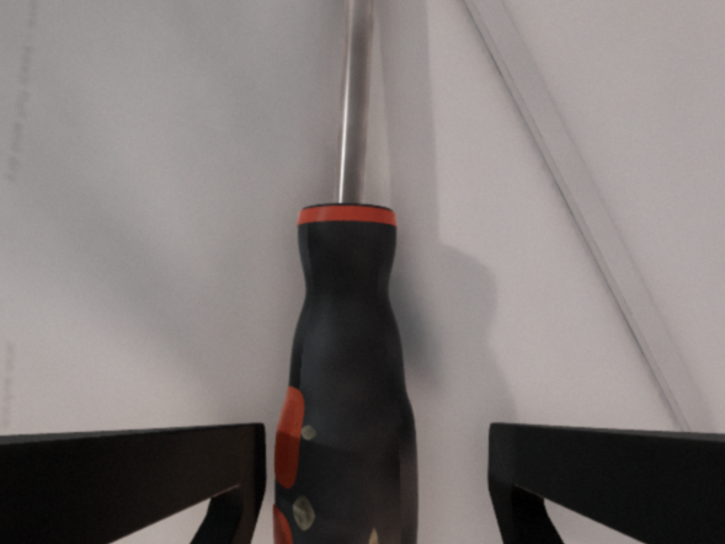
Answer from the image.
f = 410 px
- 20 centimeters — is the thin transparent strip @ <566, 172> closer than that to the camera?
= Yep
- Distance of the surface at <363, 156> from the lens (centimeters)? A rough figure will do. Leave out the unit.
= 8
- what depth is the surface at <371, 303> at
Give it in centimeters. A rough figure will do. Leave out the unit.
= 7
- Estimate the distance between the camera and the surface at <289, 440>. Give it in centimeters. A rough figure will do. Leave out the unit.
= 7
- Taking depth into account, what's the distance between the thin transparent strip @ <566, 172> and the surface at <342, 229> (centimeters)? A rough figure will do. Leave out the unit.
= 5
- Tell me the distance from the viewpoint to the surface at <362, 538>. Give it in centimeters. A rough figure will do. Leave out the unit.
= 7
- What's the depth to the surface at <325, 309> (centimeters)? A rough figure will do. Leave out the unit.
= 7
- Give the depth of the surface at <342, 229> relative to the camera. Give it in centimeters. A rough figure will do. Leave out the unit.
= 7
